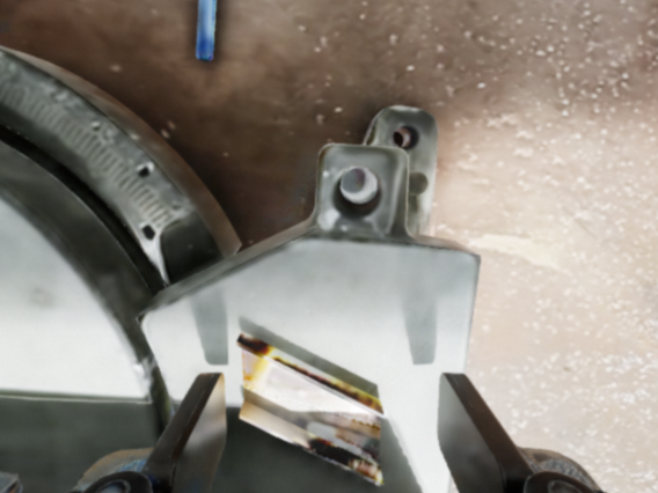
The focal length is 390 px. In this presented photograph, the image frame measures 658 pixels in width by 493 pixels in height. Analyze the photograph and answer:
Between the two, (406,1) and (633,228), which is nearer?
(406,1)

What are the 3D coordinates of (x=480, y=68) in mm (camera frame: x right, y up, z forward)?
(76, 90, 191)

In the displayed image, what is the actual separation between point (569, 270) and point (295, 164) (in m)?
0.158

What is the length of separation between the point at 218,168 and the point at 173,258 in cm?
6.7

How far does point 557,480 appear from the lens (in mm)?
69

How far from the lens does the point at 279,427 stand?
0.411 feet

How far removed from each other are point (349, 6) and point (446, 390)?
0.176 meters

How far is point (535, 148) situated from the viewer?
0.654ft

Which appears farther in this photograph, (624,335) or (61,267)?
(624,335)

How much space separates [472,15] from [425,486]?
0.672 ft

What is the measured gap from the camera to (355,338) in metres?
0.125

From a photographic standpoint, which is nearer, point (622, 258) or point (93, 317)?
point (93, 317)

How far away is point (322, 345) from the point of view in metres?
0.125

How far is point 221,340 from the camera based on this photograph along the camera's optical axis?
0.408ft

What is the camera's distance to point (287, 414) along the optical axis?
0.129 m

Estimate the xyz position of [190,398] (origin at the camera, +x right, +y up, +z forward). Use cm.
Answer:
(-3.3, -3.6, 9.5)

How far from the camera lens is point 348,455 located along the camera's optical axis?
0.428ft
